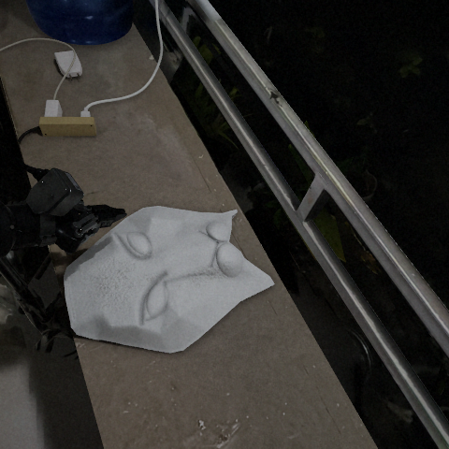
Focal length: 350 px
Prompt: whats closer to the camera the yellow-tan power strip @ 65,129 or the white animal mask @ 166,299
Response: white animal mask

Prompt: What's the actual width of the white animal mask @ 166,299, in inches?
Response: 12.2

